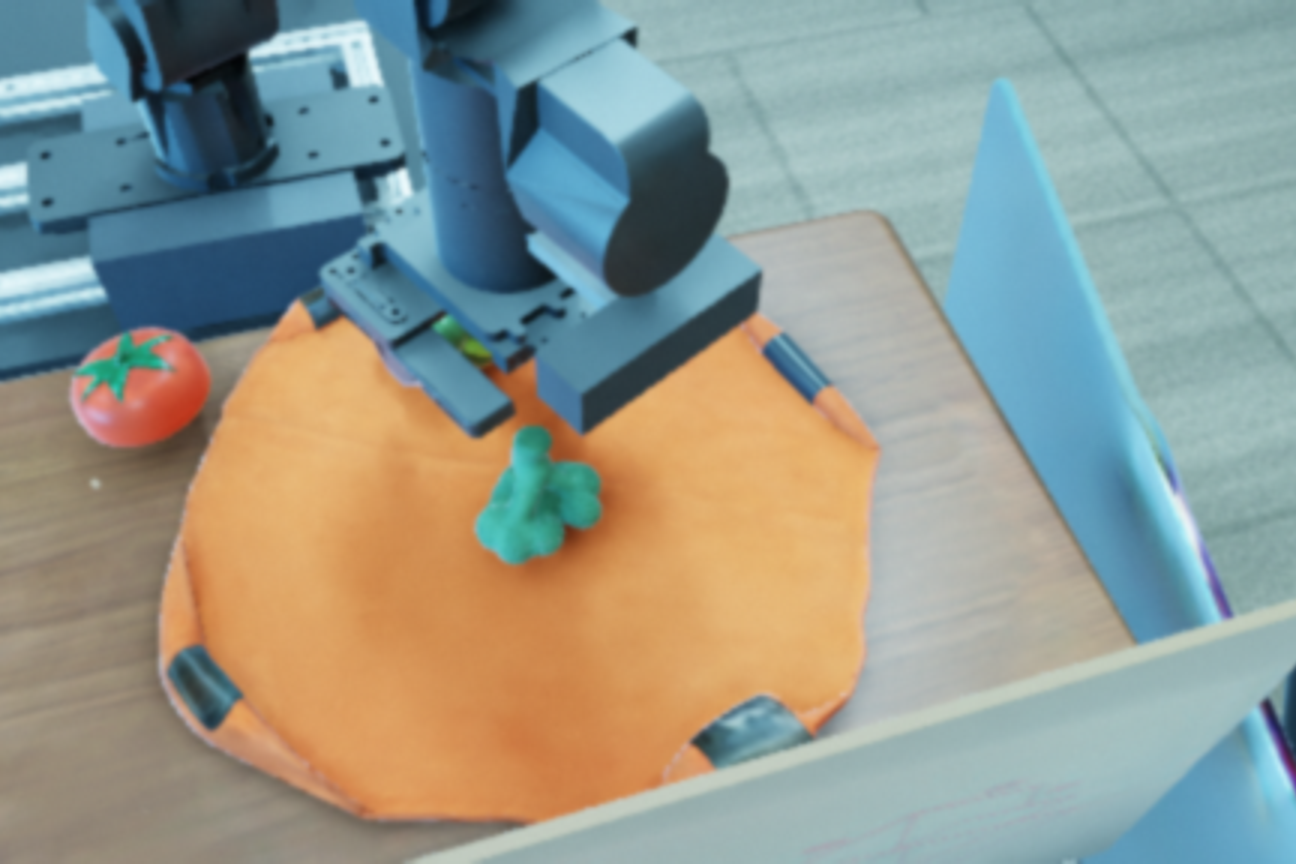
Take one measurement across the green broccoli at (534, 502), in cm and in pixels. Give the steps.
Actual span ≈ 5.3 cm
Edges: (493, 551), (570, 462)
Span in pixels = √((570 − 493)² + (551 − 462)²) = 118 px
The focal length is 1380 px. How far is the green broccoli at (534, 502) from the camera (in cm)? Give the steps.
Depth = focal length × actual span ÷ span in pixels = 1380 × 5.3 ÷ 118 = 62.0 cm
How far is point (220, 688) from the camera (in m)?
0.558
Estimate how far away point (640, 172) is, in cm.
42.8
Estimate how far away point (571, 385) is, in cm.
47.8
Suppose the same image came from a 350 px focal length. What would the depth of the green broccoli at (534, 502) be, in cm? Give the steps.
Depth = focal length × actual span ÷ span in pixels = 350 × 5.3 ÷ 118 = 15.7 cm
